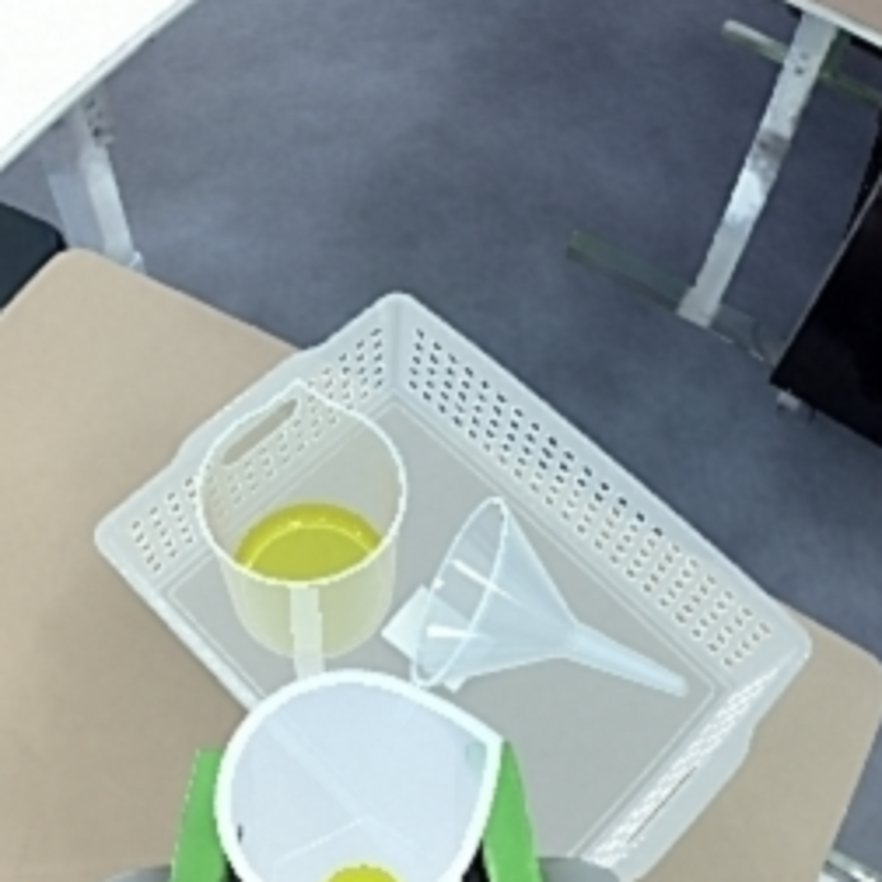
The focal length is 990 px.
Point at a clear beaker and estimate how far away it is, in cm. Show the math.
Position in the image: (288, 467)
Edges: (227, 584), (399, 458)
Size in the image = √((399 - 227)² + (584 - 458)²) = 213 px
Physical size ≈ 9.5 cm
Depth = focal length · physical size / size in the image = 990 · 9.5 / 213 = 44.2 cm
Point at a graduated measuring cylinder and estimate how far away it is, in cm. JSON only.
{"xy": [344, 873], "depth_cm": 30.4}
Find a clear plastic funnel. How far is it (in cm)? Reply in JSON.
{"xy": [505, 607], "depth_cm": 44.1}
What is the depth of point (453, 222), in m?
1.78
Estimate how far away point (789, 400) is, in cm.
156.0
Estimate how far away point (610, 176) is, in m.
1.85
